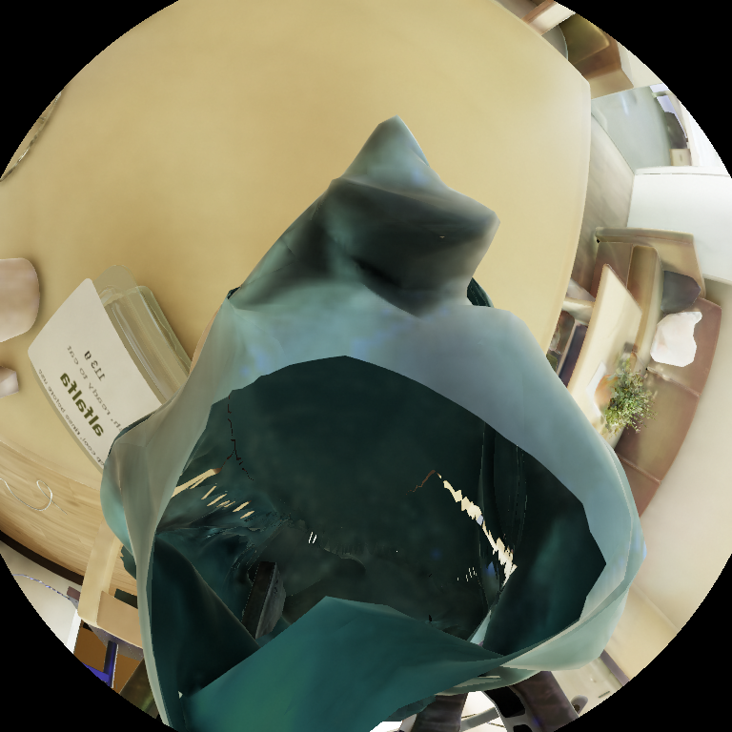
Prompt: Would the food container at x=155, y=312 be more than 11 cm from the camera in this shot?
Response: yes

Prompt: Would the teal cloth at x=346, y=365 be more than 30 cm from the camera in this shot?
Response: no

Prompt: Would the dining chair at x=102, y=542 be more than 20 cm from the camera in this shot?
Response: yes

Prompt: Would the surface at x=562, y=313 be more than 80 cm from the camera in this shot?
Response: yes

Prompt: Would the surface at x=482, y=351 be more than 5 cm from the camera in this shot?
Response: no

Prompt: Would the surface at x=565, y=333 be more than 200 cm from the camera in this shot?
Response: no

